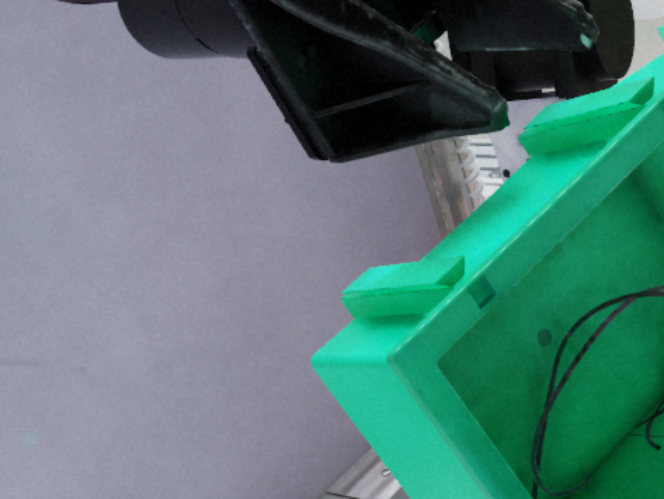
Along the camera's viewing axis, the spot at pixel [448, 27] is 600 mm out.
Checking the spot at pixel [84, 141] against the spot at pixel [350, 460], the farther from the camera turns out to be the spot at pixel [350, 460].
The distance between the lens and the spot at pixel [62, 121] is 1077 mm.
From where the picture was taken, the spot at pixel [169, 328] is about 1152 mm away.
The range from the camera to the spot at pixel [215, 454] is 1190 mm.
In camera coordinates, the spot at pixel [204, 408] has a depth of 1180 mm.
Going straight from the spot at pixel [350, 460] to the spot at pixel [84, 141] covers 366 mm.
